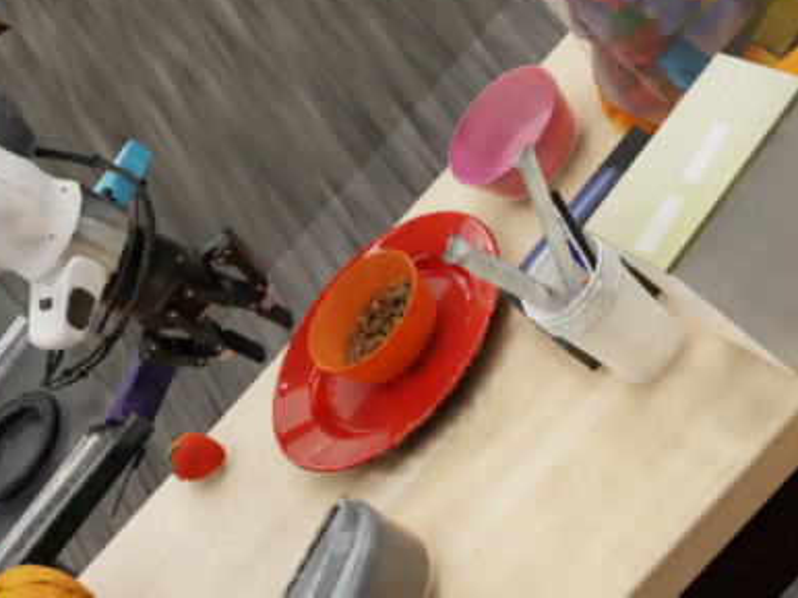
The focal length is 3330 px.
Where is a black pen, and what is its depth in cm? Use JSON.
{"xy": [571, 222], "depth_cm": 252.4}
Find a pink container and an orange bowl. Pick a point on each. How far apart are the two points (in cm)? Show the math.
Pink container: at (511, 98), depth ≈ 286.3 cm
Orange bowl: at (414, 321), depth ≈ 276.4 cm
Offset across the image ≈ 20.7 cm
Depth offset = 286.3 − 276.4 = 9.9 cm
Straight-line distance = √(offset across the image² + depth offset²) = √(20.7² + 9.9²) = 22.9 cm
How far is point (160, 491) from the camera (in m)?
2.959
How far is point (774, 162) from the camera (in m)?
2.374
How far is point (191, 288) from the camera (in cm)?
272.9
